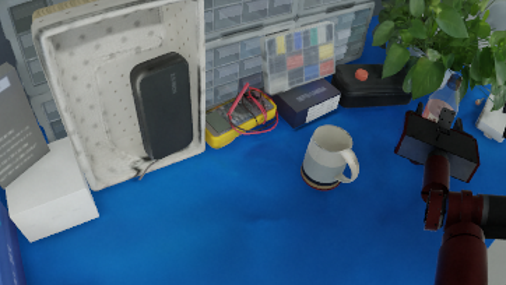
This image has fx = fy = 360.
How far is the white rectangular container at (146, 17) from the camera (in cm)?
58.1
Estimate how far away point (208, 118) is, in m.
0.759
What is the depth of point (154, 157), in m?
0.681
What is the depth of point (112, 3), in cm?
47.5
